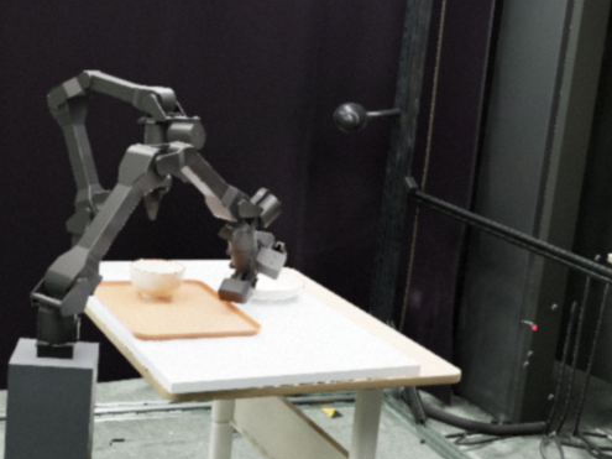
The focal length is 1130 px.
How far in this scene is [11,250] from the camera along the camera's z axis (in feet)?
11.115

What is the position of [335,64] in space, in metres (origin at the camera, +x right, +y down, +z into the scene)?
(0.095, -0.524, 3.610)

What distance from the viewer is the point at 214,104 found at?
3.514 metres

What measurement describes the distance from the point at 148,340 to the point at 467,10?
194.9cm

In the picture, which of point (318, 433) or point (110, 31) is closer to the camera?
point (318, 433)

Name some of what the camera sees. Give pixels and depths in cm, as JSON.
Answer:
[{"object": "white bowl", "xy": [156, 280], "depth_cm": 230.7}]

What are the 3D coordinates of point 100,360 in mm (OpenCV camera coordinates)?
(-657, 420, 3625)

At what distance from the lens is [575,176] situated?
3.445 meters

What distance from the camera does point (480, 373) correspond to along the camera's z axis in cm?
373.6

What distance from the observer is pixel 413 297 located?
383.6 centimetres

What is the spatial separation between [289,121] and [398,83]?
1.182 ft

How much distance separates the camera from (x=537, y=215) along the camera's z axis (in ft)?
11.451

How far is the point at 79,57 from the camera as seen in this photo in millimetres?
3288

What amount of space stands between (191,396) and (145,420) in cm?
153.0

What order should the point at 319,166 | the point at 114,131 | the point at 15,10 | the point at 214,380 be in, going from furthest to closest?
the point at 319,166 > the point at 114,131 > the point at 15,10 > the point at 214,380

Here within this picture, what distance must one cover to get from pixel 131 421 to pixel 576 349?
1384mm

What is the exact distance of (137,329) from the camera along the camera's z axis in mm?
2133

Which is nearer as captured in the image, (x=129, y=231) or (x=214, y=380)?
(x=214, y=380)
